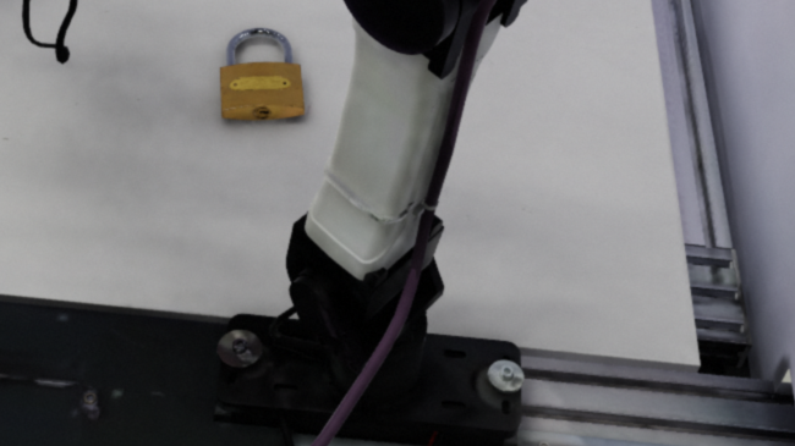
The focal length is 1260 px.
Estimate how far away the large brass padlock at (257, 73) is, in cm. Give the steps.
Physical size ≈ 6.6 cm
Edge pixels: (220, 76), (300, 71)
Size in the image = √((300 - 220)² + (76 - 71)²) = 80 px
Distance from the camera = focal length · physical size / size in the image = 1260 · 6.6 / 80 = 104.0 cm
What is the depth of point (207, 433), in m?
0.822
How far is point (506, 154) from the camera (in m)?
1.023
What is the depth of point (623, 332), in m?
0.909
